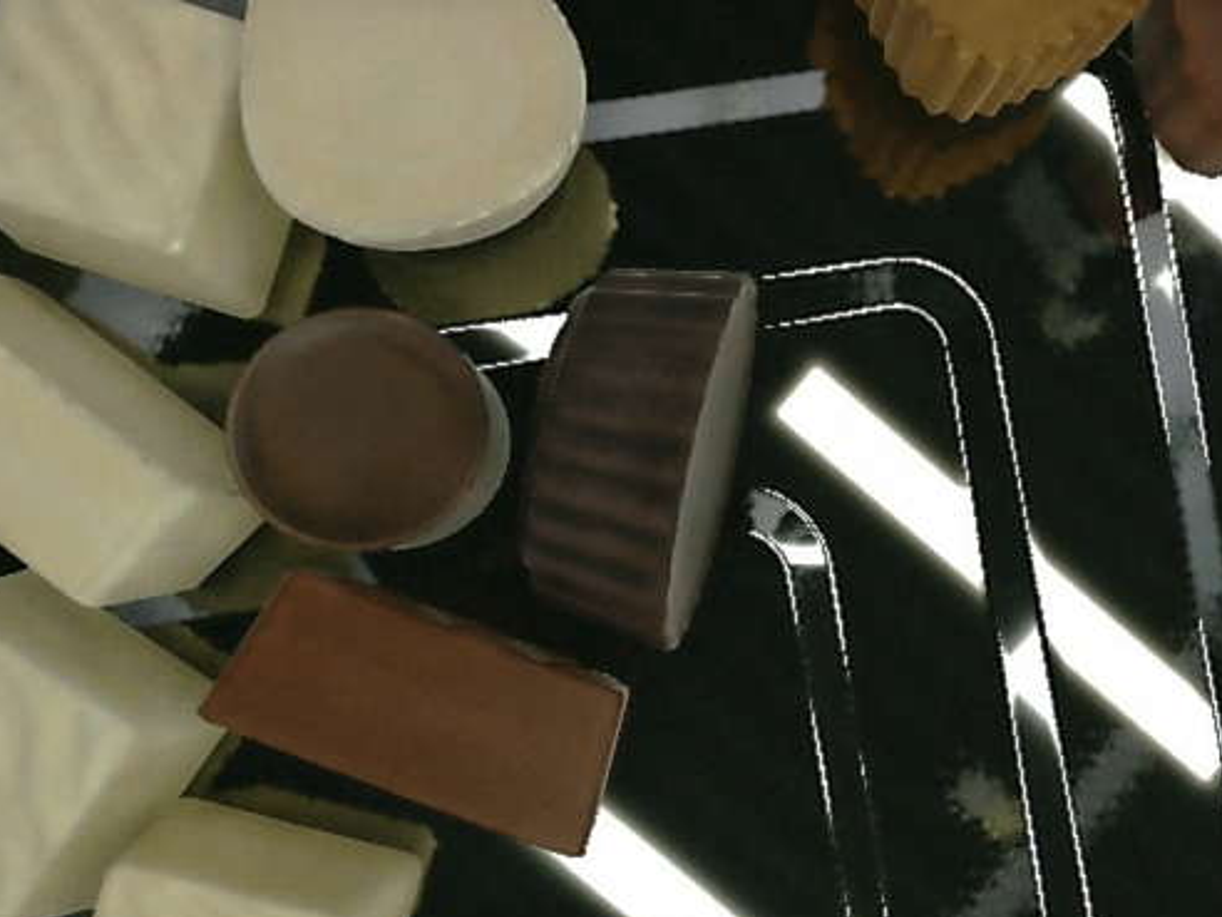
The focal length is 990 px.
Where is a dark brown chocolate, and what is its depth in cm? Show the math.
Location: (336, 441)
Opposite edges: (268, 340), (456, 528)
Size in pixels = √((456 - 268)² + (528 - 340)²) = 266 px
True size ≈ 2.4 cm
Distance = focal length · true size / size in pixels = 990 · 2.4 / 266 = 8.9 cm
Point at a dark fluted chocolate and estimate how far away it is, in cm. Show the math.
Location: (617, 542)
Opposite edges: (596, 623), (666, 271)
Size in pixels = √((666 - 596)² + (623 - 271)²) = 359 px
True size ≈ 3.4 cm
Distance = focal length · true size / size in pixels = 990 · 3.4 / 359 = 9.4 cm
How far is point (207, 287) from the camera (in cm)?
9.9
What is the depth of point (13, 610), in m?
0.095
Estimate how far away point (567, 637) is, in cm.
10.8
